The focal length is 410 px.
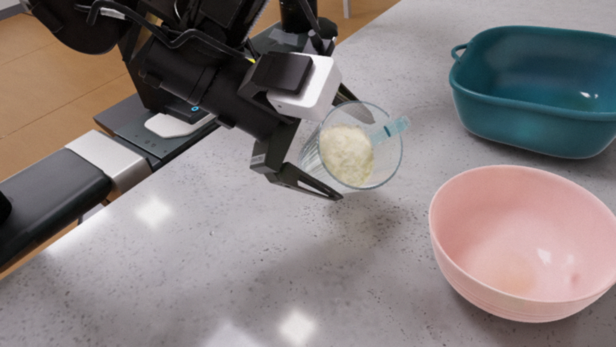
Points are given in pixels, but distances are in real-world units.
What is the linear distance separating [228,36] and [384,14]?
0.69 metres

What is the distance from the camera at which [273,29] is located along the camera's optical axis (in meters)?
0.90

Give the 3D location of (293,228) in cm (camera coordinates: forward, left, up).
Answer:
(46.2, 1.7, -6.2)

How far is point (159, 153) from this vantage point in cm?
64.0

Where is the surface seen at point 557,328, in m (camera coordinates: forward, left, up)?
(0.341, -0.209, -0.129)

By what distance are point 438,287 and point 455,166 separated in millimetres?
176

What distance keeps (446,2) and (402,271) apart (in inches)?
28.09

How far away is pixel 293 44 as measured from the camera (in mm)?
823

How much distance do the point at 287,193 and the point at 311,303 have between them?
15.6cm

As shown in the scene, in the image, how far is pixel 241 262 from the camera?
43.5 cm

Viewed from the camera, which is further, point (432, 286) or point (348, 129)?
point (348, 129)

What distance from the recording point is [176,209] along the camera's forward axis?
20.07 inches

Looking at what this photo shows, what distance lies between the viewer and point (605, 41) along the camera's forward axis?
21.19 inches

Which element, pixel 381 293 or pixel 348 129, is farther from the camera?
pixel 348 129

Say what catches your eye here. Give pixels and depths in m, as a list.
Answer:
- clear cup (390, 137): 0.391 m
- pink bowl (494, 253): 0.397 m
- teal container (563, 88): 0.583 m

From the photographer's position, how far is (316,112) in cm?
28.0

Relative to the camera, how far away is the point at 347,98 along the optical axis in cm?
40.6

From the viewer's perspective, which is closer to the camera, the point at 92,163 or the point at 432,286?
the point at 432,286
